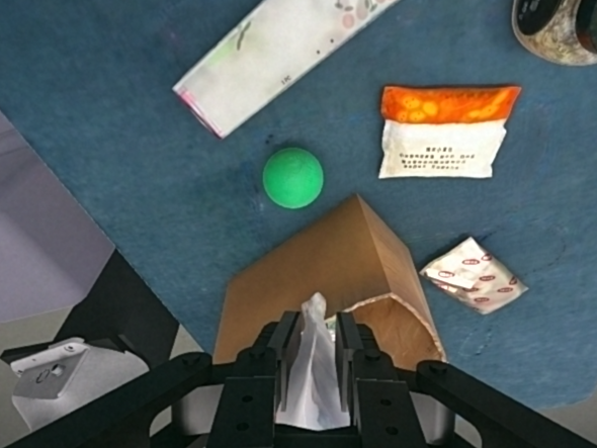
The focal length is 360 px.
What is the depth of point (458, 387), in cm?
9.4
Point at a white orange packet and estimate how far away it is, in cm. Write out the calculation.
Location: (448, 124)
Edges: (383, 132), (505, 132)
Span in pixels = 505 - 383 = 122 px
Actual span ~ 12.8 cm
Depth = focal length * actual span / span in pixels = 360 * 12.8 / 122 = 37.8 cm
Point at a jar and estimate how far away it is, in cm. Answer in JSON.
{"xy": [555, 16], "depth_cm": 25.5}
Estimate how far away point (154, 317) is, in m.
0.687
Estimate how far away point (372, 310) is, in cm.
46.6
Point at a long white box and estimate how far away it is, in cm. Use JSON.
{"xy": [262, 47], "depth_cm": 28.5}
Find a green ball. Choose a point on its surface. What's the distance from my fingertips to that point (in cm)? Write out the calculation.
Where the fingertips would meet: at (316, 340), depth ~ 14.7 cm
Green ball: at (300, 182), depth ~ 34.9 cm
Ahead = object depth - fingertip depth = 34.9 - 14.7 = 20.2 cm
Right of the fingertips ~ -1.5 cm
Down from the fingertips ~ -8.6 cm
Distance = sqrt(ahead**2 + right**2 + down**2) = sqrt(20.2**2 + (-1.5)**2 + (-8.6)**2) = 22.0 cm
